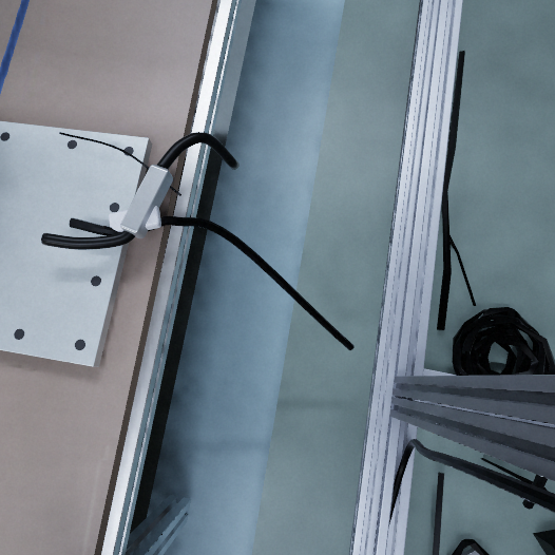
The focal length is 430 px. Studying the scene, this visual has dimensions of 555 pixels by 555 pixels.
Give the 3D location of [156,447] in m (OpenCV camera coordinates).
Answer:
(-0.322, 0.453, 1.131)

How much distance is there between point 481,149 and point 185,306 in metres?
0.81

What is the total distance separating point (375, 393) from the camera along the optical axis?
676 mm

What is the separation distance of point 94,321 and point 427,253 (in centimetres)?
52.1

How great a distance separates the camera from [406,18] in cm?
86.0

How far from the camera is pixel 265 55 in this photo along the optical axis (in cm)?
96.9

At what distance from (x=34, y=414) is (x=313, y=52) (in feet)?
2.92

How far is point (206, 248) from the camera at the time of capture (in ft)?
2.87

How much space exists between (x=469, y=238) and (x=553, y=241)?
0.14 meters

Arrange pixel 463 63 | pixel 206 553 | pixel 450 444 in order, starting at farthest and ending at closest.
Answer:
pixel 463 63
pixel 206 553
pixel 450 444

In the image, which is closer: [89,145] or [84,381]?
[84,381]

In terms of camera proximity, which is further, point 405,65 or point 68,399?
point 405,65

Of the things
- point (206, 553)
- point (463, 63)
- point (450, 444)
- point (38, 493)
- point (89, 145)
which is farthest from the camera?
point (463, 63)

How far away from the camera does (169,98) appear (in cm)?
49.6

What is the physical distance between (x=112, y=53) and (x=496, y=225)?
0.65 meters

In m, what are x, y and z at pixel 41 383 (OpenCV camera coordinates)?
(-0.238, 0.107, 0.428)

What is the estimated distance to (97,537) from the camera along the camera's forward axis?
39.4 cm

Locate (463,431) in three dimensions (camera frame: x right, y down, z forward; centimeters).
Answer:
(17.4, 14.4, 40.9)

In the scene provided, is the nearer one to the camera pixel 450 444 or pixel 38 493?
pixel 38 493

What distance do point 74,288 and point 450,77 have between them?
28.15 inches

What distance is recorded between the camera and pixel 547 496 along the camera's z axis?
24.3 cm

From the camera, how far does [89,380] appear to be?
16.82 inches

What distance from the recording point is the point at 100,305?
42.8 centimetres
